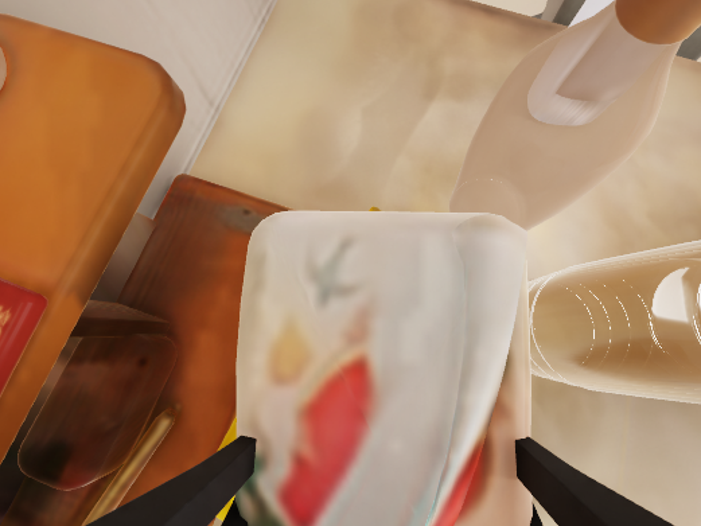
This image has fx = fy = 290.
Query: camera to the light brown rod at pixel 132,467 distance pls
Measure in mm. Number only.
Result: 207
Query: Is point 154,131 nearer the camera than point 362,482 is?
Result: no
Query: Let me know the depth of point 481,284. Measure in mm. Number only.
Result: 74
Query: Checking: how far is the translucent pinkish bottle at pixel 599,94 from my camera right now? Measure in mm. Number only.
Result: 104
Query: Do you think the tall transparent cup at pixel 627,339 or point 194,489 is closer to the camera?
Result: point 194,489
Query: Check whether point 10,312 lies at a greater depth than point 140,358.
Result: no
